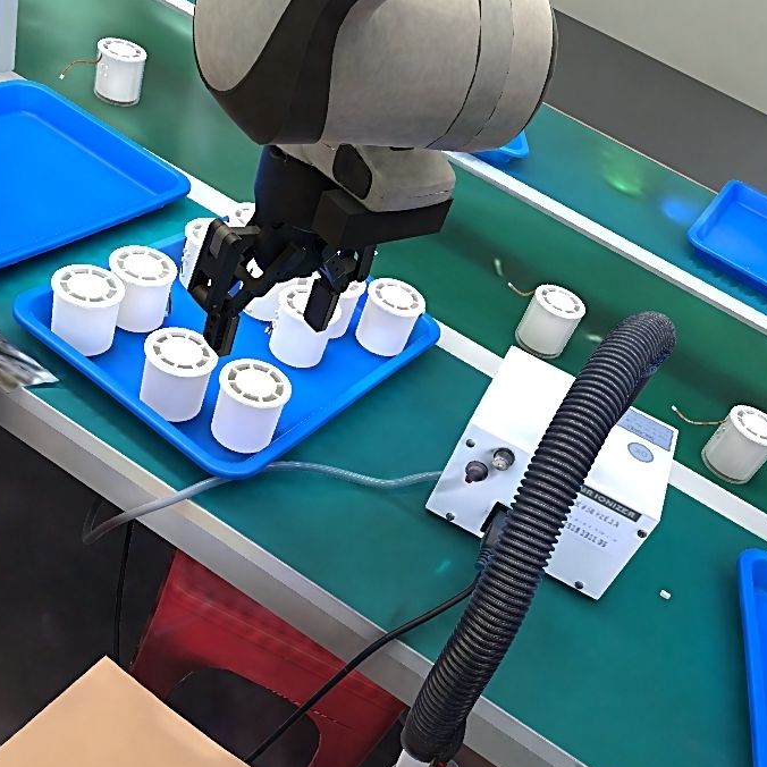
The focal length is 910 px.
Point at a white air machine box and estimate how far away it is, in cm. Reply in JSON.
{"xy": [582, 520], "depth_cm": 68.9}
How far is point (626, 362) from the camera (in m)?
0.464
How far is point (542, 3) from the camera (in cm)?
43.8
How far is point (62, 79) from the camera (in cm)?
111.2
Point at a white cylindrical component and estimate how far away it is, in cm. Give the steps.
Position in the image: (247, 424)
Edges: (227, 447), (265, 362)
Apparent span = sqrt((265 - 227)**2 + (447 - 362)**2) = 93 px
Physical span ~ 7.5 cm
Distance from the camera = focal length * physical span / apparent span = 910 * 7.5 / 93 = 73.4 cm
